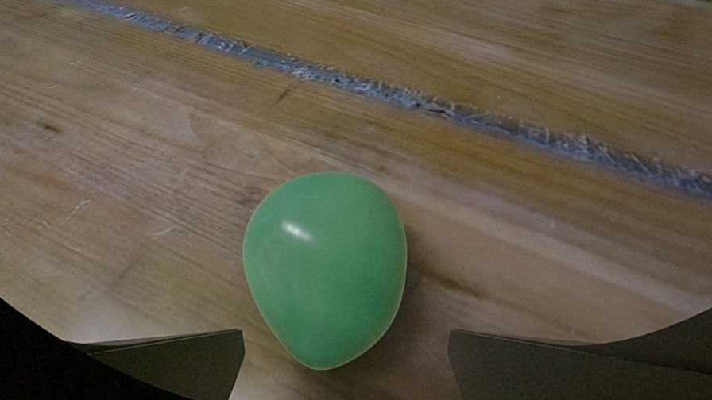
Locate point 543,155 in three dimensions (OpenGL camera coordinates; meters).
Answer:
(0.123, 0.030, -0.218)

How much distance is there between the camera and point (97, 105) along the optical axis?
242 mm

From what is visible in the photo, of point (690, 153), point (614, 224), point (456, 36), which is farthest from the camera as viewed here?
point (456, 36)

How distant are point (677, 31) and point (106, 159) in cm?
47.7

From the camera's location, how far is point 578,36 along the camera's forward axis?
0.950 ft

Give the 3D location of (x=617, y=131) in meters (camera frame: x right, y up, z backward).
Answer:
(0.181, 0.048, -0.230)

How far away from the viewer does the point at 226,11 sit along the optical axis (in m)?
0.312

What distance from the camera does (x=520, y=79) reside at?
0.259 metres

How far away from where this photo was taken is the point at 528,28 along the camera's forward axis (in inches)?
11.65

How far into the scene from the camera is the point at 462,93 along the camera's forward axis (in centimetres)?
25.0

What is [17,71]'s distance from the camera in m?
0.263

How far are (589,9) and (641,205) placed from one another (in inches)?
8.87

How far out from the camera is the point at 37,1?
32.2 cm

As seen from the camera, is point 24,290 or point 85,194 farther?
point 85,194

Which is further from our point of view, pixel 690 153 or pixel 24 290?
pixel 690 153

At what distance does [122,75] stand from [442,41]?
270 mm

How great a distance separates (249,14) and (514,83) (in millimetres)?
249
